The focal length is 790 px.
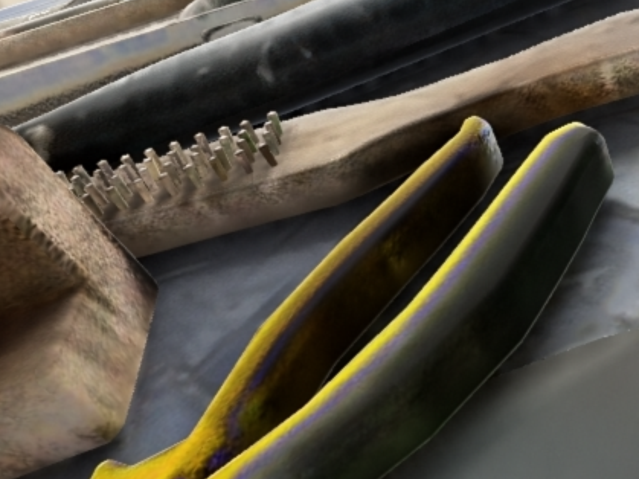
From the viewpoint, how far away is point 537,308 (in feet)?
0.514

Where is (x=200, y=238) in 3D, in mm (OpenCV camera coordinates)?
(-32, -1, 234)

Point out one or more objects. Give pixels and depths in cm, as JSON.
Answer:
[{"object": "wooden wire brush", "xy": [334, 148], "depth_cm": 22.0}]

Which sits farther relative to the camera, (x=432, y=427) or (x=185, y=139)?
(x=185, y=139)

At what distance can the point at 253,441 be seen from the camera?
0.157 m

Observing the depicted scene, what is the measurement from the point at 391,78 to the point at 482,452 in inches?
6.27

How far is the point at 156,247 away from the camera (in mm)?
237

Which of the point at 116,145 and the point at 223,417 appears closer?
the point at 223,417

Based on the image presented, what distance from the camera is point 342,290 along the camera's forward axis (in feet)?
0.567

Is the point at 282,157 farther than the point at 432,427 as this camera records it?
Yes

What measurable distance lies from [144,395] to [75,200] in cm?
5.0

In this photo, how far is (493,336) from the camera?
149 millimetres

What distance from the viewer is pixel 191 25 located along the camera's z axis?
31.2cm

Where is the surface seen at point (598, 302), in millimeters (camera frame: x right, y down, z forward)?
(59, 14, 161)

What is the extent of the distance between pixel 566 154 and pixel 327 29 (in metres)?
0.109

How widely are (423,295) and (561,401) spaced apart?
3.4 centimetres

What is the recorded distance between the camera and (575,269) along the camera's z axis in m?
0.171

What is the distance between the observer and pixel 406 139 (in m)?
0.212
